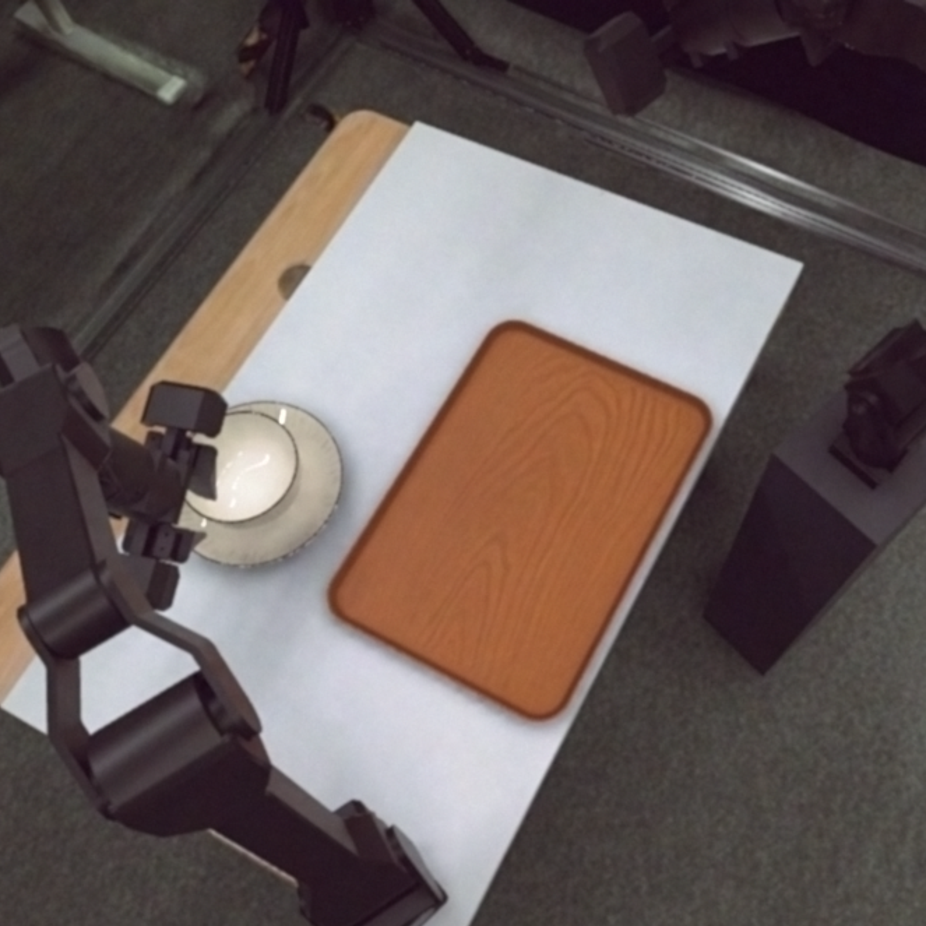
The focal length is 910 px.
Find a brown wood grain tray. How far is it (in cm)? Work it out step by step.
Position in the image: (502, 483)
Opposite edges: (434, 671), (600, 354)
Size in the image = √((600 - 434)² + (671 - 354)²) = 358 px
Physical size ≈ 37.6 cm
Depth = focal length × physical size / size in the image = 910 × 37.6 / 358 = 95.6 cm
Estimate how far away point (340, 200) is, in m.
1.094
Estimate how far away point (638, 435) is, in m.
0.941
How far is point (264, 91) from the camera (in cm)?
199.5
